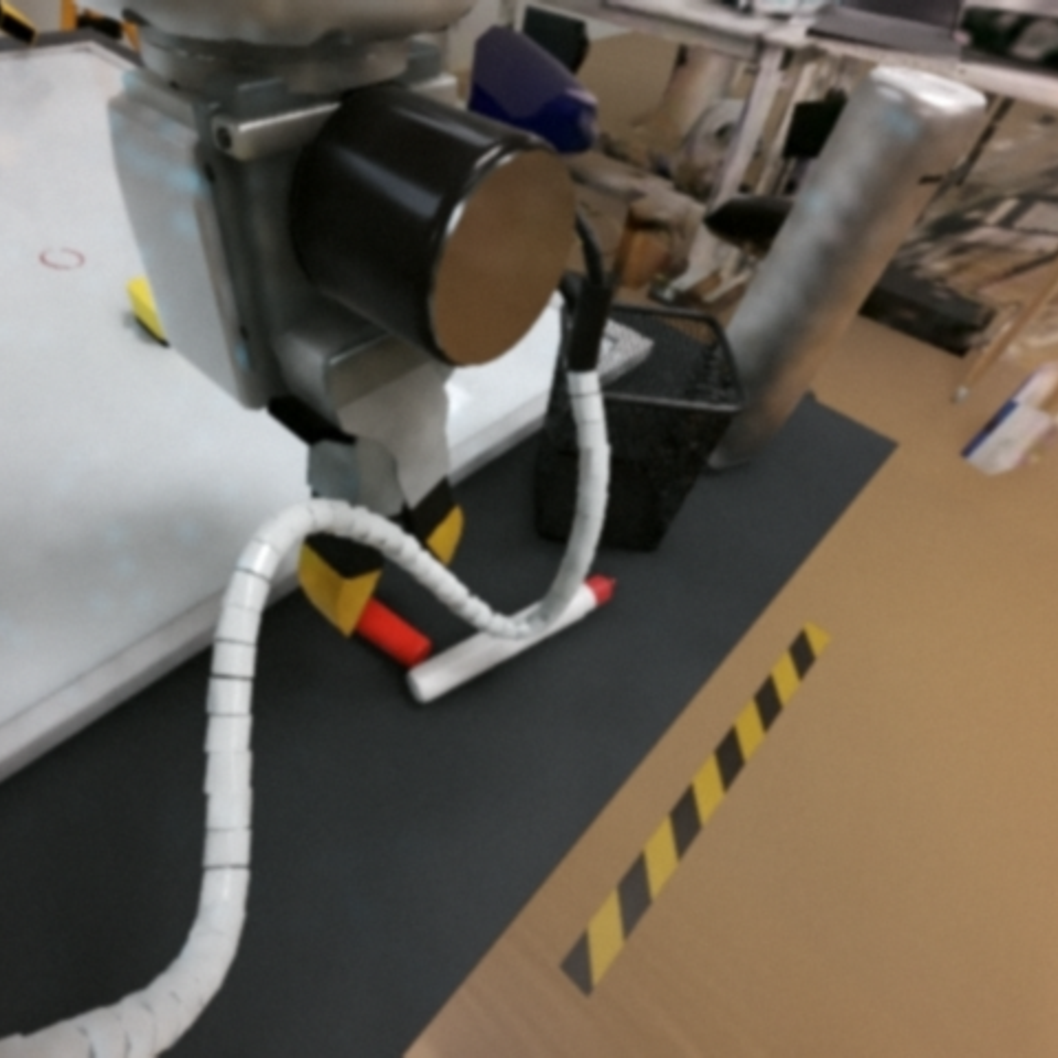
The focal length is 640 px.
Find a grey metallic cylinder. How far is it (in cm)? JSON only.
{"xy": [862, 184], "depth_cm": 28.1}
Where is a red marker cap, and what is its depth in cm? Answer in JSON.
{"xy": [406, 646], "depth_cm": 29.2}
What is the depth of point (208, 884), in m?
0.141
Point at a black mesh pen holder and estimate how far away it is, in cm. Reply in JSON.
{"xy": [644, 536], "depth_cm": 36.5}
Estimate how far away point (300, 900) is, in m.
0.236
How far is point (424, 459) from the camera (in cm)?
22.4
